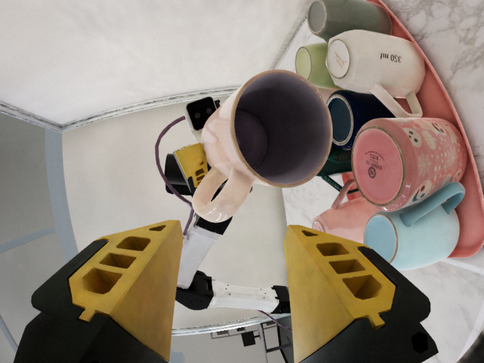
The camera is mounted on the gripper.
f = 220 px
In this image, which is closer: the white mug at column 349, row 62 or the pale peach mug at column 261, row 132? Answer: The white mug is closest.
What's the actual width across the pale peach mug at column 261, row 132? In meters, please. Answer: Best guess: 0.068 metres.
